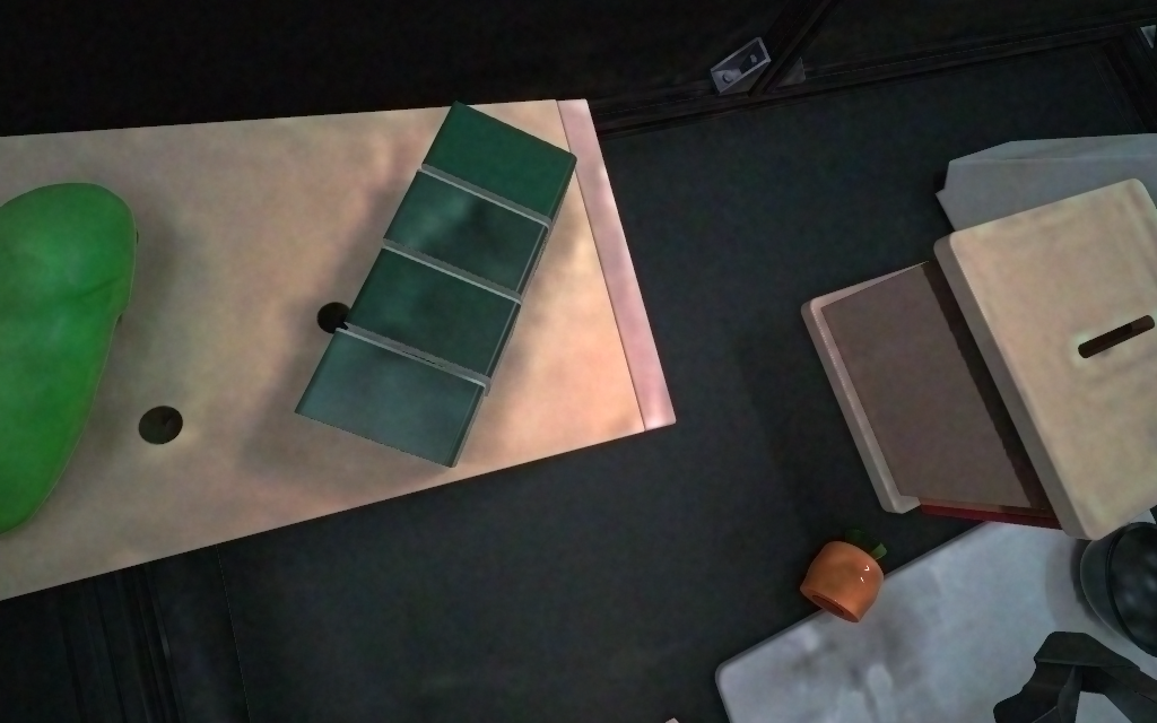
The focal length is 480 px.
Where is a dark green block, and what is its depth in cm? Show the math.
Position in the image: (434, 427)
Edge pixels: (315, 369), (470, 429)
Span in the image = sqrt((470 - 315)**2 + (429 - 369)**2) = 166 px
Actual span ~ 3.7 cm
Depth = focal length * actual span / span in the image = 480 * 3.7 / 166 = 10.7 cm
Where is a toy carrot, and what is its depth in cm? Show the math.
Position in the image: (851, 588)
Edge pixels: (828, 612), (867, 534)
Span in the image = sqrt((867 - 828)**2 + (612 - 534)**2) = 87 px
Actual span ~ 5.0 cm
Depth = focal length * actual span / span in the image = 480 * 5.0 / 87 = 27.6 cm
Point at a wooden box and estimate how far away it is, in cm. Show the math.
Position in the image: (1034, 356)
Edge pixels: (968, 227), (1060, 529)
Span in the image = sqrt((1060 - 968)**2 + (529 - 227)**2) = 316 px
Actual span ~ 15.5 cm
Depth = focal length * actual span / span in the image = 480 * 15.5 / 316 = 23.5 cm
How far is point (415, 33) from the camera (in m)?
0.227
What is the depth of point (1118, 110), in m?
0.452
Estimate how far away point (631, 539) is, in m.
0.275
